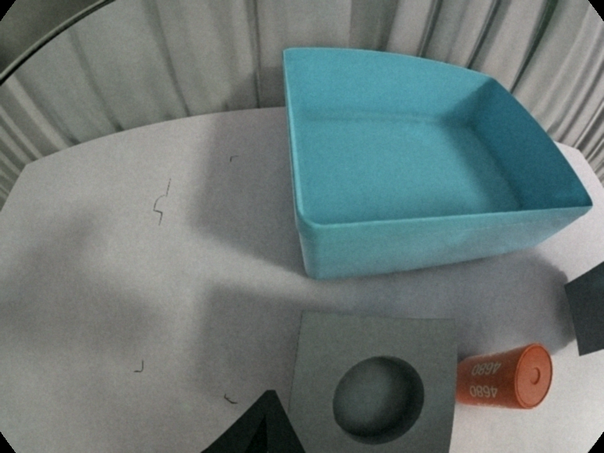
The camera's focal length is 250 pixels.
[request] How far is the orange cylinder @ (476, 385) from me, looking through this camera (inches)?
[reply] 5.0 inches
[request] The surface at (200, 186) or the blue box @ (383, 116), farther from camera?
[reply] the blue box @ (383, 116)
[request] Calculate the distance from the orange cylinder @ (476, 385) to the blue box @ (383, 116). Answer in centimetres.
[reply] 34.7 centimetres
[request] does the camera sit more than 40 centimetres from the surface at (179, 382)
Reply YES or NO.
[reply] NO
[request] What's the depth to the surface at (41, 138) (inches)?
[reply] 11.6 inches
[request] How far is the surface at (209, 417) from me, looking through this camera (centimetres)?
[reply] 15.1 centimetres
